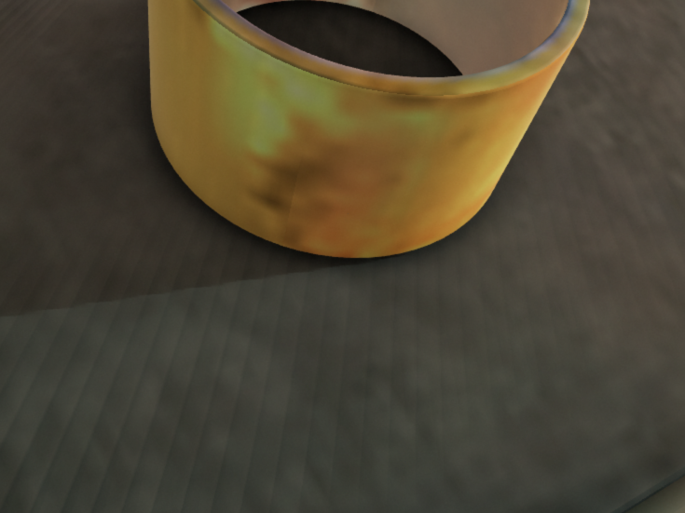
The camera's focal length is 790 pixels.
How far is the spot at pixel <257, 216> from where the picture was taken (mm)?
162 mm

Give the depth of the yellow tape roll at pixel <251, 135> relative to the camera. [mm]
144 mm

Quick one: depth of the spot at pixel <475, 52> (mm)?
198 mm

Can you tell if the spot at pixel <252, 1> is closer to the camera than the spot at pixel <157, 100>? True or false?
false

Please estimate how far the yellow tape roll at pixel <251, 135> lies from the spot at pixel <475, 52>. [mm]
80 mm

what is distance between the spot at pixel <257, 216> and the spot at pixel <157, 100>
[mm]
32 mm

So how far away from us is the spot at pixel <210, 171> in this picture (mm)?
160 mm

